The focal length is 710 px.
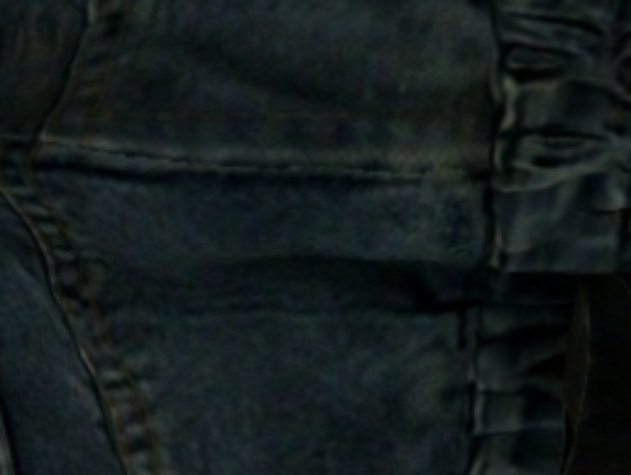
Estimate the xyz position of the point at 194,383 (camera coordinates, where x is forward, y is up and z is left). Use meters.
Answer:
(0.124, -0.026, 0.022)

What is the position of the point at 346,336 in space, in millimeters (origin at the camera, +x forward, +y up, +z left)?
(118, -17, -5)

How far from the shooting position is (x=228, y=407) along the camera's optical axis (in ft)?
0.408

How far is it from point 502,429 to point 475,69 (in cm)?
6.2

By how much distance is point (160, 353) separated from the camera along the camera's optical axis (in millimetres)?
124

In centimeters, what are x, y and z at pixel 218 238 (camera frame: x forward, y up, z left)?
(10.3, 0.0, 1.4)

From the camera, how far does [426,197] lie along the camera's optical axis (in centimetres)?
10.1

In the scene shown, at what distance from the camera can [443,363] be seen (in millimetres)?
119

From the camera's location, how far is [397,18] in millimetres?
94

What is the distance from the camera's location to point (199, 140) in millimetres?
100

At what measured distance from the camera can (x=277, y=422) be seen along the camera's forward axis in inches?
4.85

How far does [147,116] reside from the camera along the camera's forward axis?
0.101m

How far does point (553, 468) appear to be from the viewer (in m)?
0.118
